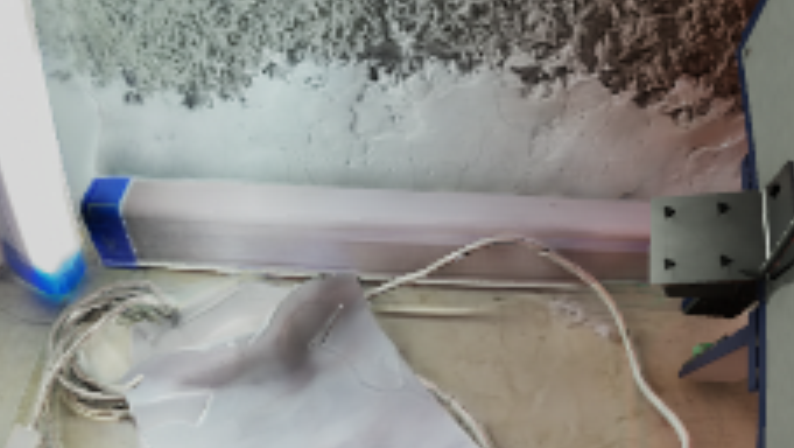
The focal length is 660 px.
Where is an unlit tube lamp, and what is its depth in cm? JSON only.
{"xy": [215, 229], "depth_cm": 27.7}
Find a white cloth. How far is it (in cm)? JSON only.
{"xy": [250, 421], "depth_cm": 23.8}
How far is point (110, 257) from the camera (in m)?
0.292
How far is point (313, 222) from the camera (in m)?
0.273
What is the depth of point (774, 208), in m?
0.160
